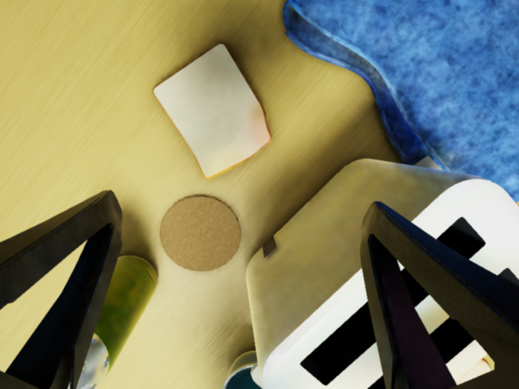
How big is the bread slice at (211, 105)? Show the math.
Real size ≈ 12.2 cm
Endpoints: (186, 64), (246, 161)
Size in pixels = √((246 - 186)² + (161 - 64)²) = 114 px
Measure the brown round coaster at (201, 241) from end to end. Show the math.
Real size ≈ 10.1 cm
Endpoints: (160, 233), (240, 233)
Size in pixels = 240 - 160 = 80 px
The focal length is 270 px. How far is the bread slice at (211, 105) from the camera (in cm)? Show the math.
Depth = focal length · real size / size in pixels = 270 · 12.2 / 114 = 28.9 cm
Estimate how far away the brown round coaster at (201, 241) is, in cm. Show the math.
Depth = focal length · real size / size in pixels = 270 · 10.1 / 80 = 34.1 cm
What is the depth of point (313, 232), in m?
0.26
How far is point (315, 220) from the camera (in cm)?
27.4
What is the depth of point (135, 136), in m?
0.32
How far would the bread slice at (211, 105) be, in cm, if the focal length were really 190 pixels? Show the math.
Depth = focal length · real size / size in pixels = 190 · 12.2 / 114 = 20.3 cm
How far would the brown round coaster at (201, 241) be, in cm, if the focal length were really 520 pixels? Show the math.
Depth = focal length · real size / size in pixels = 520 · 10.1 / 80 = 65.7 cm
